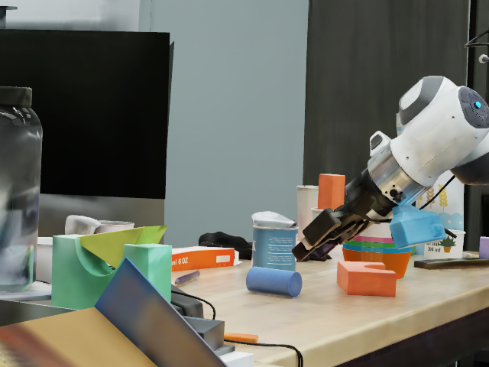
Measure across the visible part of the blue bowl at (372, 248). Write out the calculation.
Physical size: about 11.5 cm
Edge pixels: (343, 247), (410, 250)
Apparent size = sqrt((410 - 343)^2 + (250 - 247)^2) = 67 px
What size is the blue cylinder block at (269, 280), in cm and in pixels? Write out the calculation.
Physical size: about 8.5 cm
Edge pixels: (246, 278), (301, 285)
Apparent size = sqrt((301 - 246)^2 + (285 - 278)^2) = 55 px
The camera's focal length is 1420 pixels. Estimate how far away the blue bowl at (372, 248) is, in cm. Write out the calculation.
Distance from the camera = focal length * physical size / apparent size = 1420 * 11.5 / 67 = 243.7 cm
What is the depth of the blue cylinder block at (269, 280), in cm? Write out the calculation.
Distance from the camera = focal length * physical size / apparent size = 1420 * 8.5 / 55 = 219.5 cm
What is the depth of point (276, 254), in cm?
230.1
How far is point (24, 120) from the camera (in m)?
1.58
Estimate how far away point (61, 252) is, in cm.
155.7
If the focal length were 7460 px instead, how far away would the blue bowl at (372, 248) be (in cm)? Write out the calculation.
Distance from the camera = focal length * physical size / apparent size = 7460 * 11.5 / 67 = 1280.4 cm
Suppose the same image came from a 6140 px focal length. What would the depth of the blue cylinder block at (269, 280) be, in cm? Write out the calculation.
Distance from the camera = focal length * physical size / apparent size = 6140 * 8.5 / 55 = 948.9 cm
